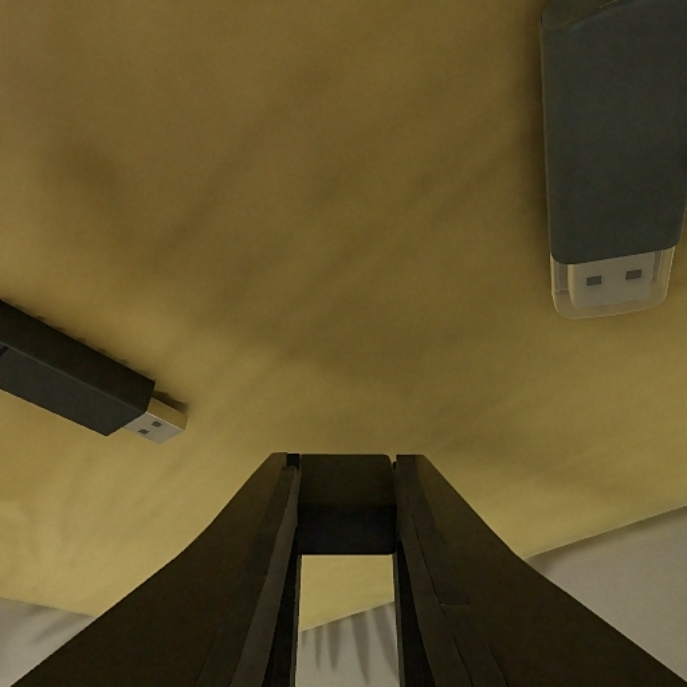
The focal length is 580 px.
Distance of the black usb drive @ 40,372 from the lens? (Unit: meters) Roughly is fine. 0.12 m.
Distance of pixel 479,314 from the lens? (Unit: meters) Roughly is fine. 0.12 m.
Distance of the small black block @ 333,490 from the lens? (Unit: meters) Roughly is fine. 0.09 m.
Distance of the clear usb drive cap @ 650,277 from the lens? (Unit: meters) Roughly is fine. 0.09 m.
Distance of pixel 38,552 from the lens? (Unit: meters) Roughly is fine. 0.25 m.
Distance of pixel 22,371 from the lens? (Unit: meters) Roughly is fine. 0.12 m.
